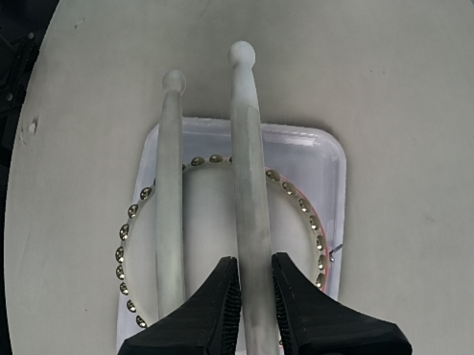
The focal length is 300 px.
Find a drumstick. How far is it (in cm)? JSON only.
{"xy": [248, 228], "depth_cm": 11.8}
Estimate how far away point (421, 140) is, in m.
0.29
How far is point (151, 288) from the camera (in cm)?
14.3
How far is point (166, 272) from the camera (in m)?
0.13
